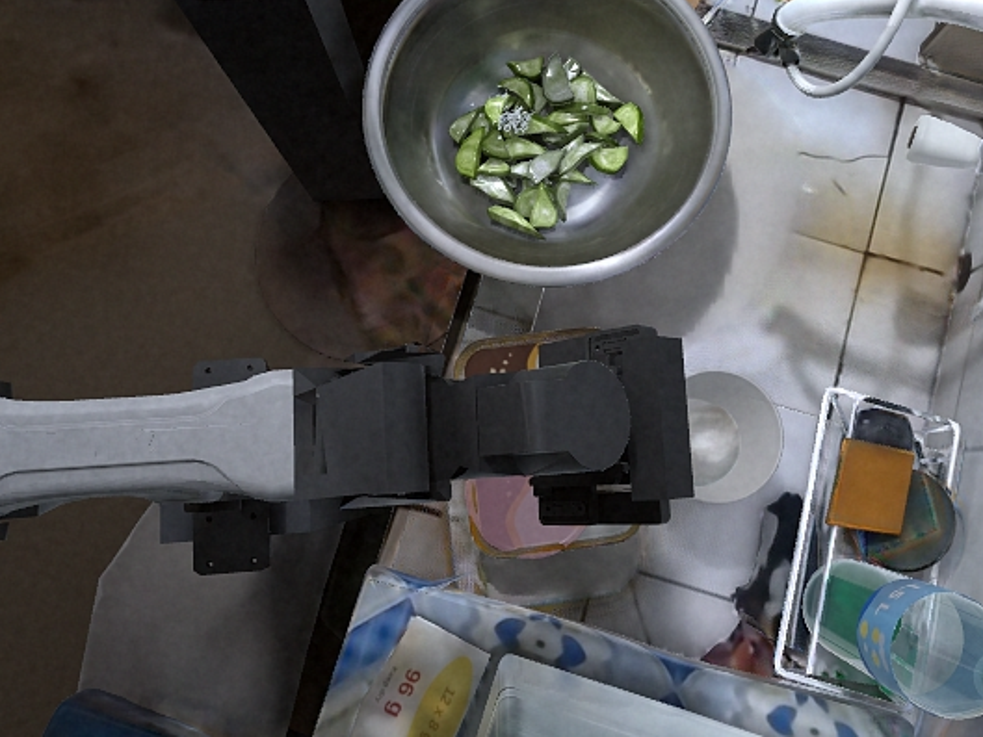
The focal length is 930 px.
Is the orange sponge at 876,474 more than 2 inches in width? yep
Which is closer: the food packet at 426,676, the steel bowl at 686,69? Of the steel bowl at 686,69 and the food packet at 426,676, the one nearer the lens is the food packet.
